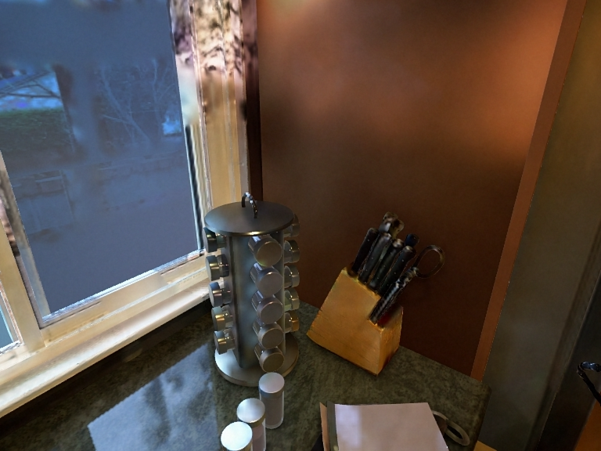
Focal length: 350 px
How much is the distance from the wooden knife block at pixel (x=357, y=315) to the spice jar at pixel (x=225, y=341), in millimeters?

266 millimetres

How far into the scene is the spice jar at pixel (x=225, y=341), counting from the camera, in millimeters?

697 millimetres

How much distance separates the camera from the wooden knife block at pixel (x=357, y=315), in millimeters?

692 millimetres

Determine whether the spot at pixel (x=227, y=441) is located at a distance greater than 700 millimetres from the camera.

no

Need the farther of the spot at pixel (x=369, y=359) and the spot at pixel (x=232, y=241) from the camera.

the spot at pixel (x=369, y=359)

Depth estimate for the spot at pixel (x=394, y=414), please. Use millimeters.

596 millimetres

